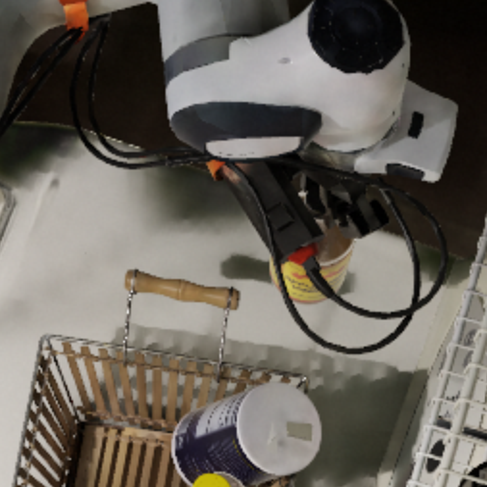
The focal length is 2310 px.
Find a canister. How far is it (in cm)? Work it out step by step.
Position in the image: (233, 428)
Edge pixels: (233, 394), (259, 482)
Size in the image = sqrt((259 - 233)^2 + (482 - 394)^2) = 92 px
Real size: about 8.3 cm
Depth = focal length * real size / size in the image = 2310 * 8.3 / 92 = 208.4 cm
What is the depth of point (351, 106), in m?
1.644
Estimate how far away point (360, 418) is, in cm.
224.0
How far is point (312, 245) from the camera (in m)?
1.756
